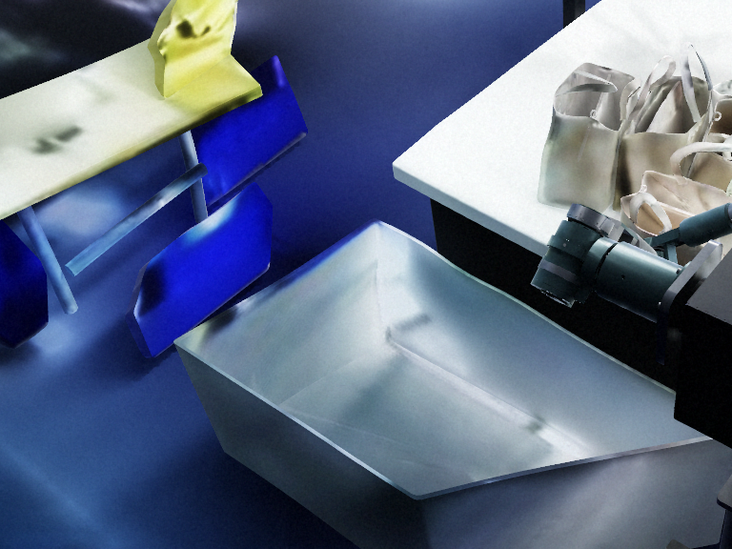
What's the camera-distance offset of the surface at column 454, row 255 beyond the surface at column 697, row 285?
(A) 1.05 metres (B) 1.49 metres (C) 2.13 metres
B
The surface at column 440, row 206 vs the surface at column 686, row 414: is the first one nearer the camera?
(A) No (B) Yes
A
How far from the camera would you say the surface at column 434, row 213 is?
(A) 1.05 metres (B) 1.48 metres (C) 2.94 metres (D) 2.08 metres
C
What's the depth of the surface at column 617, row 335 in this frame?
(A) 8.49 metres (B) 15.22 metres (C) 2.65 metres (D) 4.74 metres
C
